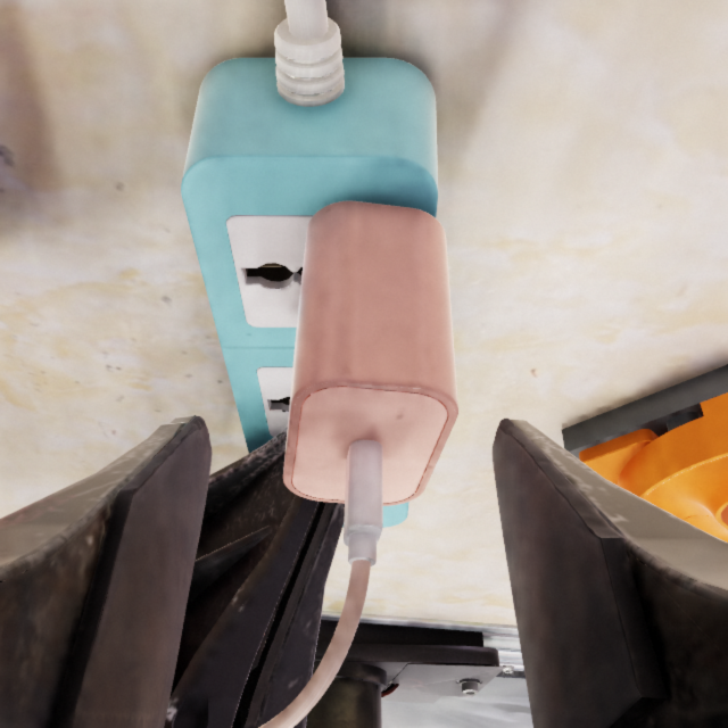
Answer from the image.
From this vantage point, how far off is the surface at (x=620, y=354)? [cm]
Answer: 23.1 centimeters.
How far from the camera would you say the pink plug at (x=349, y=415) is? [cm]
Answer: 12.3 centimeters.
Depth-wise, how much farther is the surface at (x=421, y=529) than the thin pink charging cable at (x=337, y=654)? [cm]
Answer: 22.1 centimeters.
